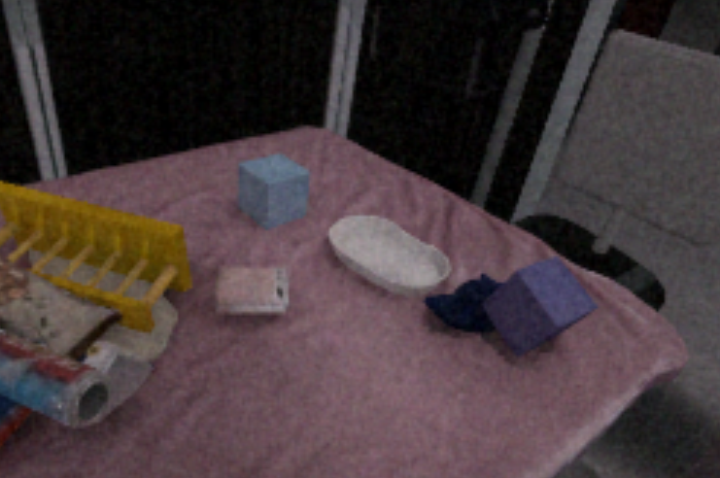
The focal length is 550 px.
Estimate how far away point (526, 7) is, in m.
0.317
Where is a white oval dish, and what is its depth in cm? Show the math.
Position in the image: (406, 257)
Edges: (333, 224), (437, 283)
Apparent span = sqrt((437 - 333)^2 + (283 - 224)^2) = 120 px
Physical span: about 16.1 cm
Distance from the camera = focal length * physical span / apparent span = 550 * 16.1 / 120 = 73.8 cm
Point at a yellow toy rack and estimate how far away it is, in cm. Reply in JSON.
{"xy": [53, 237], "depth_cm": 61.6}
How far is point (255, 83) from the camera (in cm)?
120.8
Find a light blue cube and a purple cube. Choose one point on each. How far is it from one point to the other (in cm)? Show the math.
Light blue cube: at (260, 185), depth: about 72.0 cm
Purple cube: at (540, 313), depth: about 55.7 cm
Offset in the image plane: about 34.2 cm
Depth offset = 72.0 - 55.7 = 16.3 cm
Straight-line distance = sqrt(offset in the image plane^2 + depth offset^2) = sqrt(34.2^2 + 16.3^2) = 37.9 cm
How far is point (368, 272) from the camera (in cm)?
67.0
